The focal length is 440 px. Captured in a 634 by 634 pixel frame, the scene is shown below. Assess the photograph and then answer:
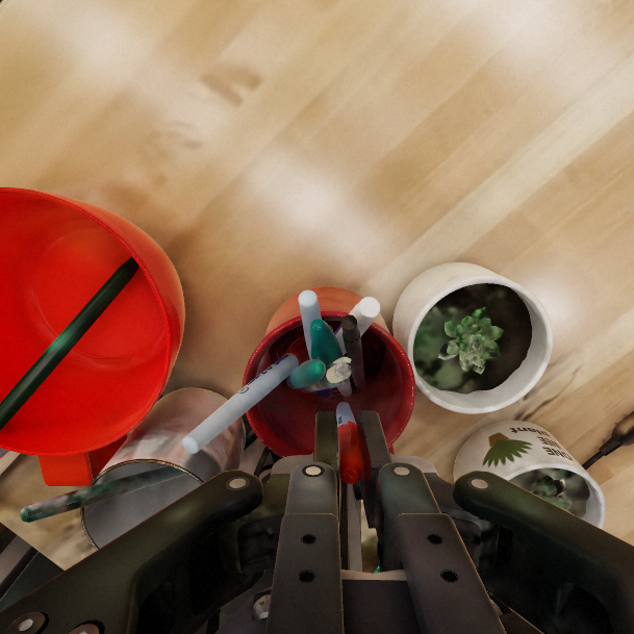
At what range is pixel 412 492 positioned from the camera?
10.5 centimetres

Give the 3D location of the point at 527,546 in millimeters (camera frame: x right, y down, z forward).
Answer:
(50, 54, 104)

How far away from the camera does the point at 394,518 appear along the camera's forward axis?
9.7 centimetres

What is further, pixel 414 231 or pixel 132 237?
pixel 414 231

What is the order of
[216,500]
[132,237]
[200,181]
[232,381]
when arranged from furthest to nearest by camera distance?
[232,381], [200,181], [132,237], [216,500]

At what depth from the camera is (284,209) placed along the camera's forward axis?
27.9 cm

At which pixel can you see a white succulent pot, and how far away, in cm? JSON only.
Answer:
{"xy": [460, 317], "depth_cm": 26.1}

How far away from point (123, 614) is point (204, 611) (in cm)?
3.2

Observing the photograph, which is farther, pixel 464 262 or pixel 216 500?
pixel 464 262

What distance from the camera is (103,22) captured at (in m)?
0.252

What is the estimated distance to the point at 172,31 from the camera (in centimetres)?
25.3

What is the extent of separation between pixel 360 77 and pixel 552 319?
197 mm

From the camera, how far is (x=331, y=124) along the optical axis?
0.871ft

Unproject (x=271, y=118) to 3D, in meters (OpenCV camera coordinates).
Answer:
(-0.027, -0.118, 0.265)

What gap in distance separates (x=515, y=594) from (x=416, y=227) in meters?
0.217

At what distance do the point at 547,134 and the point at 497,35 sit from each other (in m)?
0.063

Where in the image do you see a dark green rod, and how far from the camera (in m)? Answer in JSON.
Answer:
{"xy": [27, 388], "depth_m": 0.239}

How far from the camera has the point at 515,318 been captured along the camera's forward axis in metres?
0.259

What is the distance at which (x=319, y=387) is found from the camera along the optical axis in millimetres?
223
